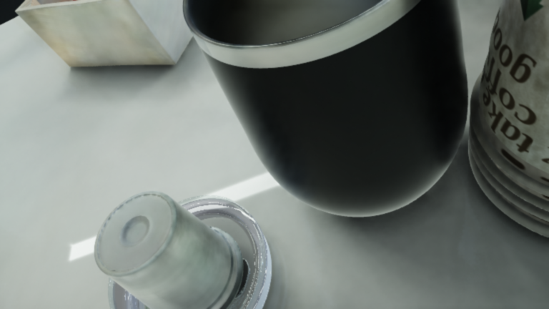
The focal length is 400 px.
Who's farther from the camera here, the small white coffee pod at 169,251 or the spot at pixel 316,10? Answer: the spot at pixel 316,10
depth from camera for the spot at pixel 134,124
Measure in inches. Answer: 11.5 in
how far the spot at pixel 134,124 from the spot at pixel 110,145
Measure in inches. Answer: 0.9 in
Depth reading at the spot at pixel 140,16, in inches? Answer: 11.1 in
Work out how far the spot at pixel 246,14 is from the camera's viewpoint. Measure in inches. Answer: 6.3 in
